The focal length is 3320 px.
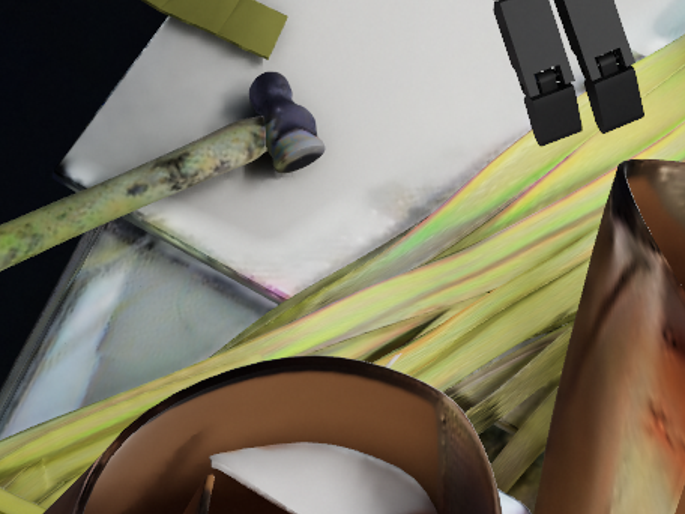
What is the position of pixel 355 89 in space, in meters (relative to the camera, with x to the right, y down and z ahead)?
(0.008, -0.099, 1.967)

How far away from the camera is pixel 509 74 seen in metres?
1.97

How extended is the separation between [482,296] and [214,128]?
191 mm

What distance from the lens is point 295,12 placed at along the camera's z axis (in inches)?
78.02

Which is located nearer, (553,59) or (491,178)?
(553,59)

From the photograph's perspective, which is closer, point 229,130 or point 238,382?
point 238,382

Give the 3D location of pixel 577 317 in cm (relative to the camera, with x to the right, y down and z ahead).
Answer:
(12.2, 3.2, 171.8)

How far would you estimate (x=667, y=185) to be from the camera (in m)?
1.70

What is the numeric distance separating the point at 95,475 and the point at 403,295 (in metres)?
0.38

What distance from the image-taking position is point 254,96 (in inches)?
76.28

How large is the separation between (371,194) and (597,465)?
0.30 meters

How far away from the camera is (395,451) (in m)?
1.67

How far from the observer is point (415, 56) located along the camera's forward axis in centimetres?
197.4

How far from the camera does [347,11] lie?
6.505ft

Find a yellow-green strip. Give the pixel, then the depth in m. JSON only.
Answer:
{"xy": [546, 226], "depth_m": 1.915}

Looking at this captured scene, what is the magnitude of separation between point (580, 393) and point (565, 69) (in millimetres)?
170

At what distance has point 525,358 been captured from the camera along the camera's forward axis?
191.2 cm
